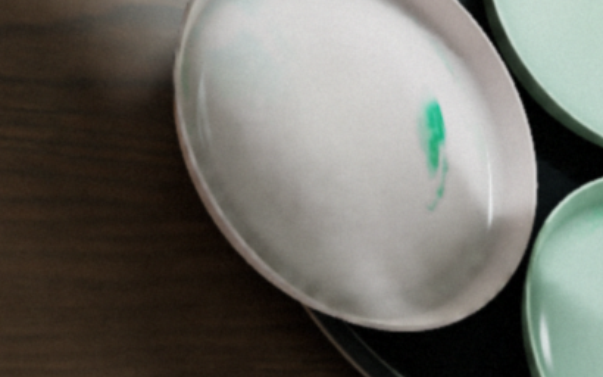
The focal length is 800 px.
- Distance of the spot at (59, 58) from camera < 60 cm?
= Yes.
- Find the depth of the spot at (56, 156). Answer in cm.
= 33.3
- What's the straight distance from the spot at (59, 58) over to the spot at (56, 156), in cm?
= 4.4
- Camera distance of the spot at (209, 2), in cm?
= 33.8
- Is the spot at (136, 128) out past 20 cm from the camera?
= Yes.
